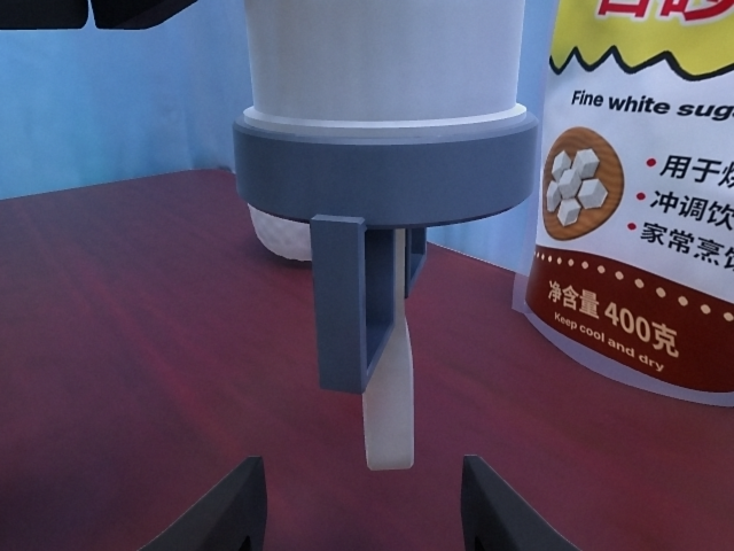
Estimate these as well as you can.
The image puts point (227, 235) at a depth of 0.467 m.
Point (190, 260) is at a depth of 0.415 m.
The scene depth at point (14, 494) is 0.199 m.
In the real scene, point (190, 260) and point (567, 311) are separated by 0.277 m, point to point.
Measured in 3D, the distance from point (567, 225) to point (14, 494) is 0.257 m.
